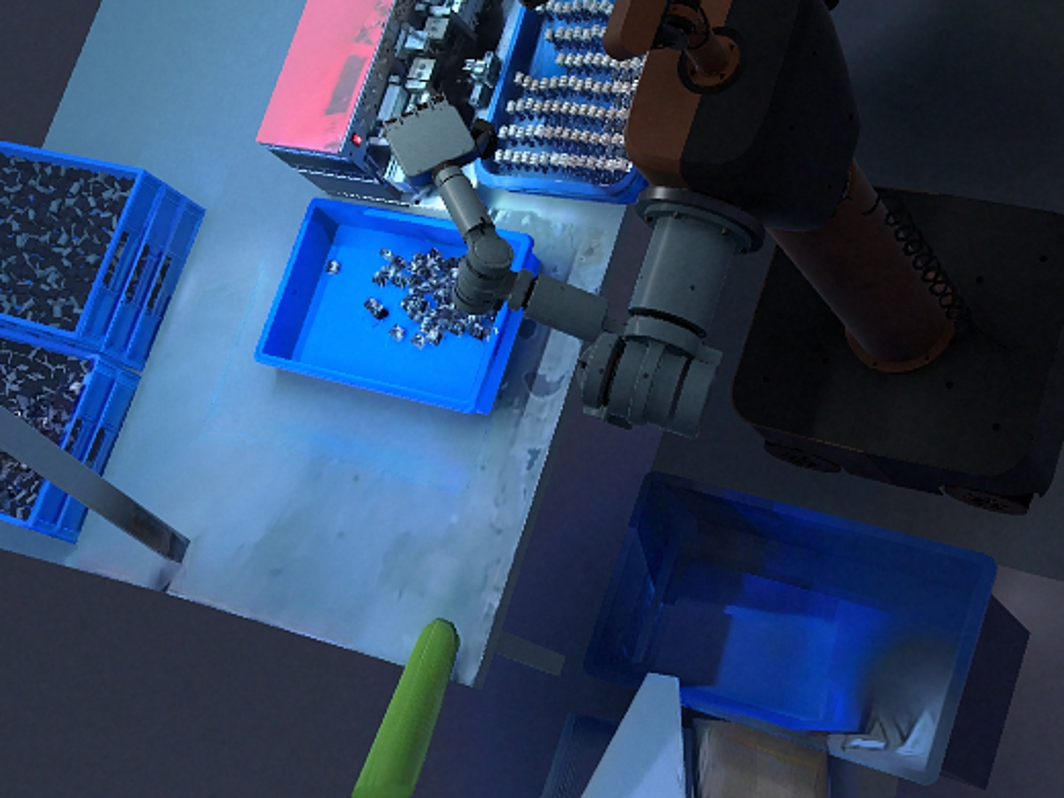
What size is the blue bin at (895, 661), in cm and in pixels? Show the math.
True size ≈ 58.8 cm
Opposite edges: (616, 563), (967, 673)
Apparent size = √((967 − 616)² + (673 − 563)²) = 368 px
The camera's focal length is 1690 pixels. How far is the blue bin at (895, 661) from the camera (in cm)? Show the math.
Depth = focal length × true size / apparent size = 1690 × 58.8 / 368 = 270.0 cm
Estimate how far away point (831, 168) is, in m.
2.20
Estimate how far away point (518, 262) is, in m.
2.61
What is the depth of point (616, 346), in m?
2.07
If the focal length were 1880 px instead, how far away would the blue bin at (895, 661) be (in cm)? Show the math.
Depth = focal length × true size / apparent size = 1880 × 58.8 / 368 = 300.4 cm
